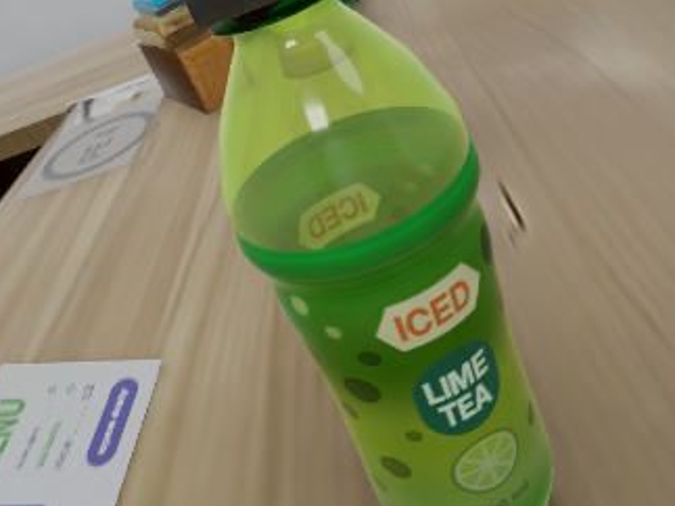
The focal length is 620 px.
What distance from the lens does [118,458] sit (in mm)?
347

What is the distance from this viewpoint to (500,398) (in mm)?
182

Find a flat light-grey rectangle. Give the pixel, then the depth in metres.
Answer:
(95, 136), 0.816 metres

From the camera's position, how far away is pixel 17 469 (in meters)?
0.367

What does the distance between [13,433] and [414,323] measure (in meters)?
0.346

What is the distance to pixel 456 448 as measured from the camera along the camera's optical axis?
0.182 meters

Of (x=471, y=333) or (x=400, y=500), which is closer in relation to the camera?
(x=471, y=333)

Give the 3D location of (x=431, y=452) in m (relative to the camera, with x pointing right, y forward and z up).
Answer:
(0.027, 0.182, -0.057)

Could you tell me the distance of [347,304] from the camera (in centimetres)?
14.9

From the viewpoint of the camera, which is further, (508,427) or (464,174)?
(508,427)

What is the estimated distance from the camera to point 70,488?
0.342m

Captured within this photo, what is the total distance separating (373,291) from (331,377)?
0.136ft

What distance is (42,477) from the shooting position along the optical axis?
35.5 cm

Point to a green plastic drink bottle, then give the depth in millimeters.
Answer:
(404, 212), 134 millimeters

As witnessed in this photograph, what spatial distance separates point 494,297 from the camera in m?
0.169

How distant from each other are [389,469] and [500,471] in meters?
0.033

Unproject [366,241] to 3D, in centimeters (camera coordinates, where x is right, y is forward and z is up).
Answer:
(0.6, 13.5, 0.3)

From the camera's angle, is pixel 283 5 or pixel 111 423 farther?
pixel 111 423

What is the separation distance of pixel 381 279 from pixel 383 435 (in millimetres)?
62
